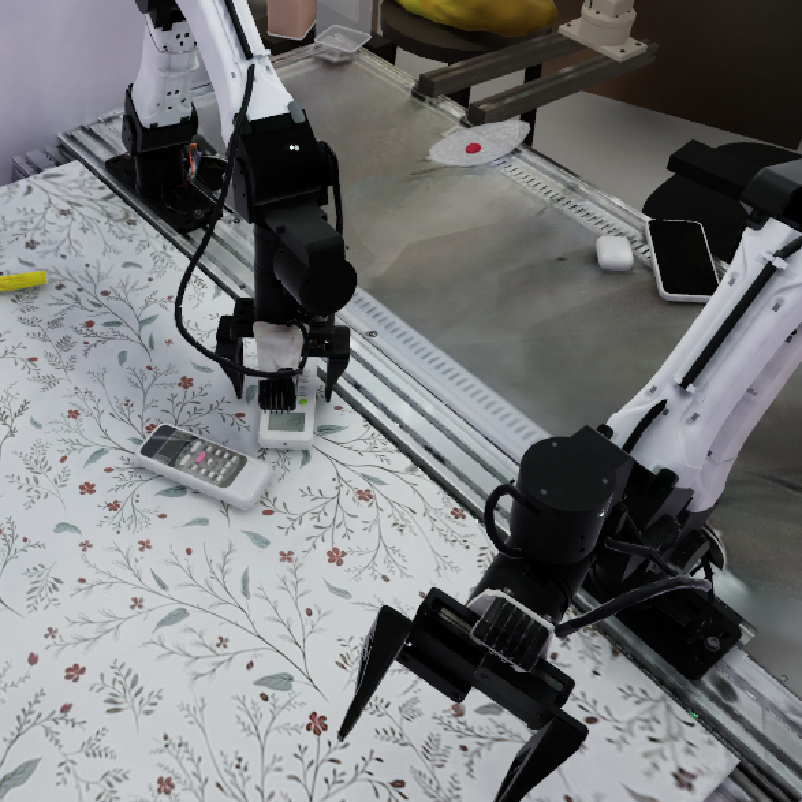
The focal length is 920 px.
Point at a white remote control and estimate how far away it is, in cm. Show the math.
Position in the image: (187, 450)
Opposite edges: (143, 441), (264, 490)
Span in the image = sqrt((264 - 143)^2 + (490 - 441)^2) = 131 px
Physical span ≈ 13.6 cm
Depth = focal length * physical span / span in the image = 920 * 13.6 / 131 = 95.5 cm
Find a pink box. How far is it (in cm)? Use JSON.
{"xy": [297, 6], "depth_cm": 150.0}
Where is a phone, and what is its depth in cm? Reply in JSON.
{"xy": [678, 268], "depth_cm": 114.1}
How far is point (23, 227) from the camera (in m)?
1.197
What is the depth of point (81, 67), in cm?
131.1
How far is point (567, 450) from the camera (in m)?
0.565
